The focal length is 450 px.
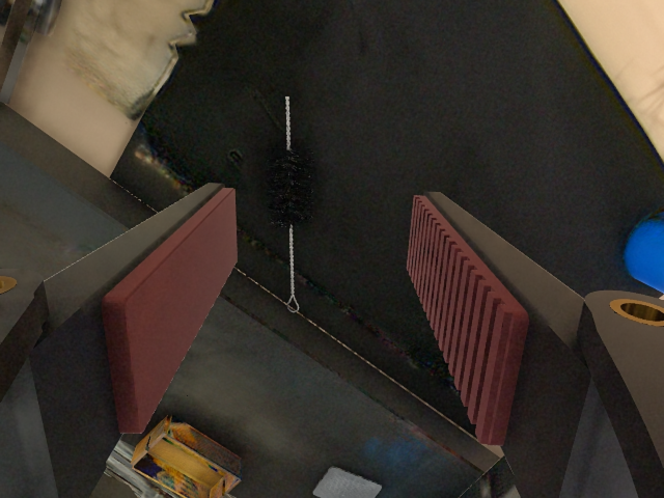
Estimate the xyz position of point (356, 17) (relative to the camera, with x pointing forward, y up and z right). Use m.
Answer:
(0.226, 0.116, 0.012)

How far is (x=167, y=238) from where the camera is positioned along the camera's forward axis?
0.262 ft

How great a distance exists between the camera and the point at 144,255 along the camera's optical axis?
0.231 ft

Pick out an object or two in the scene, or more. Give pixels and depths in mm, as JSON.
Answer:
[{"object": "small yellow trough", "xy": [168, 455], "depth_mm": 246}, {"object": "finished brush", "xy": [286, 183], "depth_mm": 241}]

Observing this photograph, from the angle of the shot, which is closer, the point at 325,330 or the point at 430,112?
the point at 430,112

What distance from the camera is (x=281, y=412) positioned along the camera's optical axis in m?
0.25

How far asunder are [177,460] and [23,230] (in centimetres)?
14.3

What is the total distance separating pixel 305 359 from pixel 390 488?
0.368ft

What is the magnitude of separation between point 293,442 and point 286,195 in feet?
0.46

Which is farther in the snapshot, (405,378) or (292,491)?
(405,378)

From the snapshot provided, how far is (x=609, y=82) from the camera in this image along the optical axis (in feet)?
0.85

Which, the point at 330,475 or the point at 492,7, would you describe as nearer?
the point at 492,7

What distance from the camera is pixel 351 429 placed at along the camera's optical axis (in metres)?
0.26

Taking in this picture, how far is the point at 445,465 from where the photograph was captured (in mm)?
285

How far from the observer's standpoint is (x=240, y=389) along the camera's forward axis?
9.56 inches

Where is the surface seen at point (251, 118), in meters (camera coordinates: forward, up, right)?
(0.235, 0.068, -0.042)

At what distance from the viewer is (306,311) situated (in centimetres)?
27.8

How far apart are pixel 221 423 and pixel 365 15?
8.96 inches
